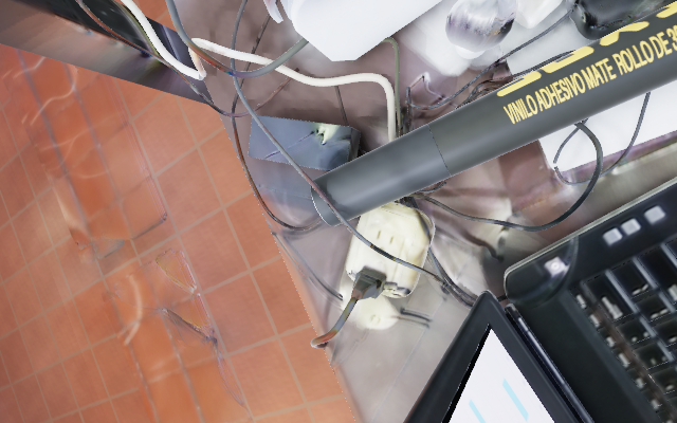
Give the depth of pixel (522, 273) relative to the camera. Round it. Say it as you would aloud. Answer: twenty-eight centimetres
Estimate the camera's range to the dark grey power plug at (367, 286). Round it. Say it as you would aloud. Answer: thirty centimetres
Tell me the distance between the camera and the black tube at (536, 97). Round it. Say it as you would aloud. Answer: twenty-five centimetres
